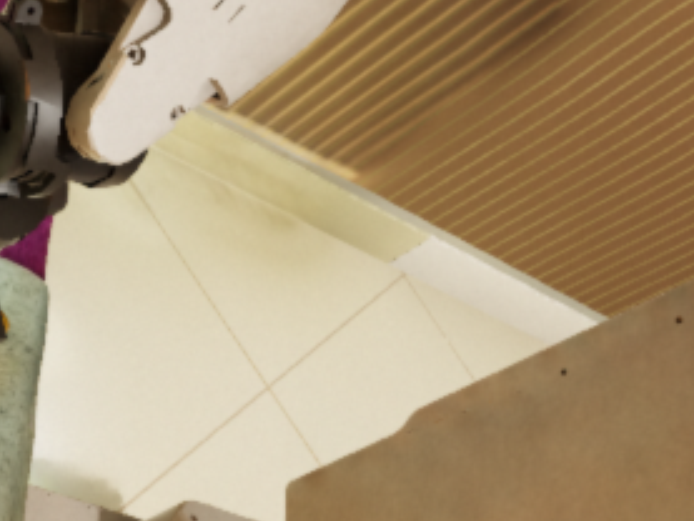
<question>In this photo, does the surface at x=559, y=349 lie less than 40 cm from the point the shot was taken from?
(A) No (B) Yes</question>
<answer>(A) No</answer>
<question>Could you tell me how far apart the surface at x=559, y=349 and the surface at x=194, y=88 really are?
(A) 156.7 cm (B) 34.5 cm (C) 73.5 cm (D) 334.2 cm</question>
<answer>(B) 34.5 cm</answer>
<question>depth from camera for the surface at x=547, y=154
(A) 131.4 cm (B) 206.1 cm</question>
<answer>(B) 206.1 cm</answer>
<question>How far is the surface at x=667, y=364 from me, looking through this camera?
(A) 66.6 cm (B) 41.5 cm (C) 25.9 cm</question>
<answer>(A) 66.6 cm</answer>
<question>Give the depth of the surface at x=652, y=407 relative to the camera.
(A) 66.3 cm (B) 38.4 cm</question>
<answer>(A) 66.3 cm</answer>
